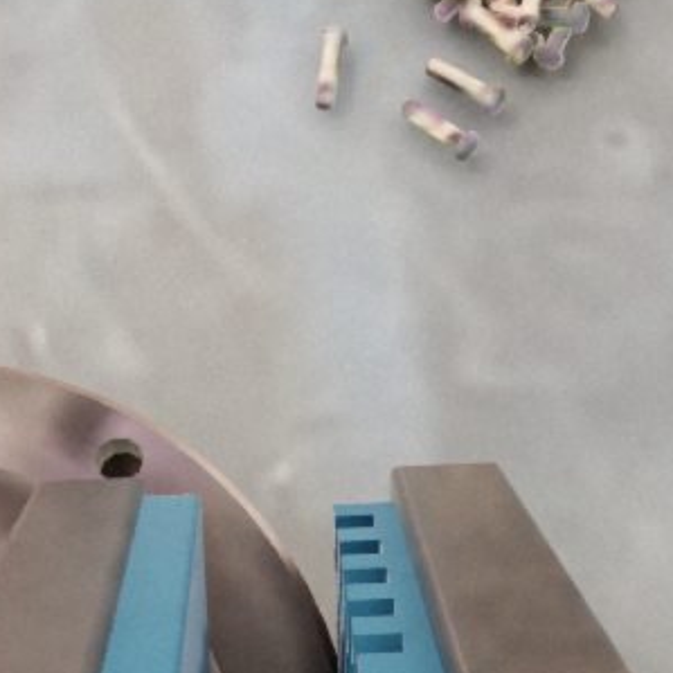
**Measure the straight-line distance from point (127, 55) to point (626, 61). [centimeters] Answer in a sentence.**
That's roughly 5 cm.

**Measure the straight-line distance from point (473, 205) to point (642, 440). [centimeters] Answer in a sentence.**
That's roughly 3 cm.

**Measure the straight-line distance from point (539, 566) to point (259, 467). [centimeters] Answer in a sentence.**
That's roughly 9 cm.

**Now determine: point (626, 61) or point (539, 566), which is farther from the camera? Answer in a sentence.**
I think point (626, 61).

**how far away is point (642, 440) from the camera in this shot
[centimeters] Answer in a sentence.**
The depth is 15 cm.

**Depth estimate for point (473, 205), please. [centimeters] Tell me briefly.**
Somewhere near 17 cm.

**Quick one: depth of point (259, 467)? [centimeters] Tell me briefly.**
Depth: 15 cm.

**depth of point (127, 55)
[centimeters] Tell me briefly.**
Depth: 17 cm.

